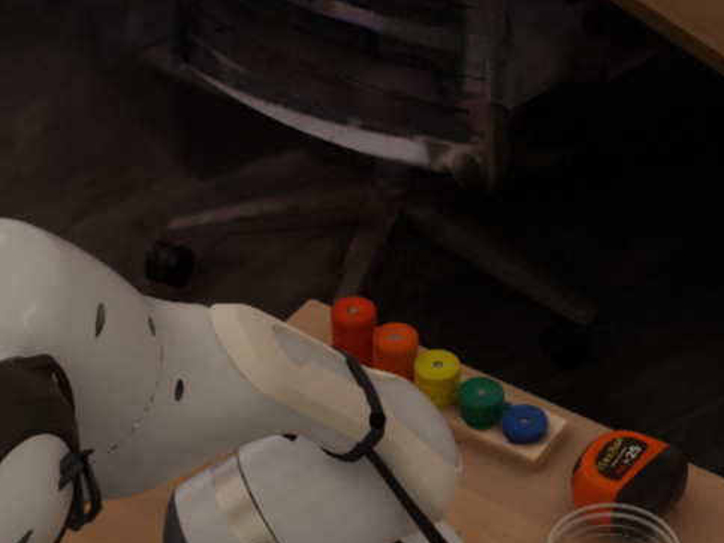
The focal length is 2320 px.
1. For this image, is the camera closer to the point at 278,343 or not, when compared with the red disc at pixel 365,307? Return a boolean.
true
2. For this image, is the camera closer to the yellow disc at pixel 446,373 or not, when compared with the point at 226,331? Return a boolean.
false
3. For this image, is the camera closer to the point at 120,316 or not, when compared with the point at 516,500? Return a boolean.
true
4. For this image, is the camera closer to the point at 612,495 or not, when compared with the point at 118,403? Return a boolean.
false
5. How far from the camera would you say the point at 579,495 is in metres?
The camera is 1.77 m from the point at 579,495.
